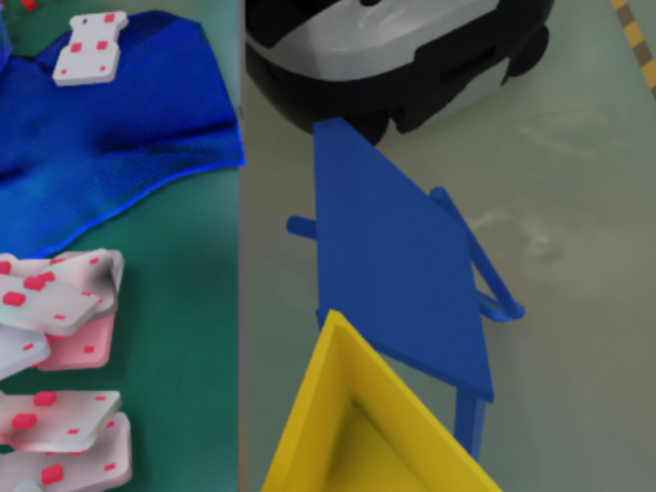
In terms of depth, which comes first from the camera: the blue stool @ <388, 290> or pixel <23, 400>? Answer in a sentence.
Of the blue stool @ <388, 290> and pixel <23, 400>, the shallower in depth is pixel <23, 400>.
What's the range from the camera to pixel <123, 25>? Answer in a sentence.
The camera depth at pixel <123, 25> is 98.4 cm.
How far does the camera sit from the blue cloth @ <161, 109>? Answer in a sentence.
Along the camera's viewing axis, the blue cloth @ <161, 109> is 88.1 cm out.
Guess how far pixel <126, 36> is from the lens. Answer in a sentence.
Pixel <126, 36> lies at roughly 97.5 cm from the camera.
Going by depth from the camera, is pixel <314, 367> the nearer one relative to pixel <442, 345>?
yes
